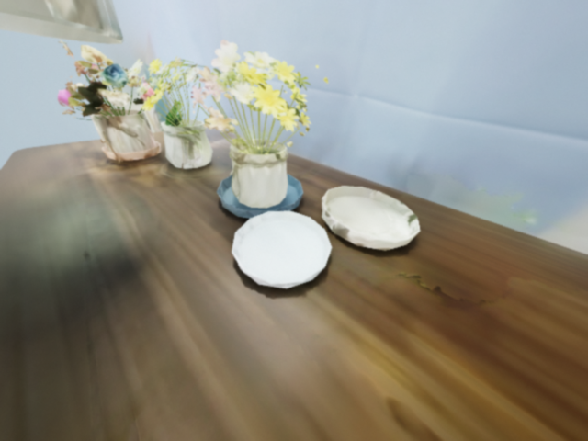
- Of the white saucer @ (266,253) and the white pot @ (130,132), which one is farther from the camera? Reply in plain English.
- The white pot, by depth.
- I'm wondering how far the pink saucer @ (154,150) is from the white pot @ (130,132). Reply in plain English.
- Around 5.0 centimetres, point to point.
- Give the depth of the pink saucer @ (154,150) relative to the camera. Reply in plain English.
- I'd estimate 41.2 centimetres.
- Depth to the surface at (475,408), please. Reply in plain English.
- The surface at (475,408) sits about 11.1 centimetres away.
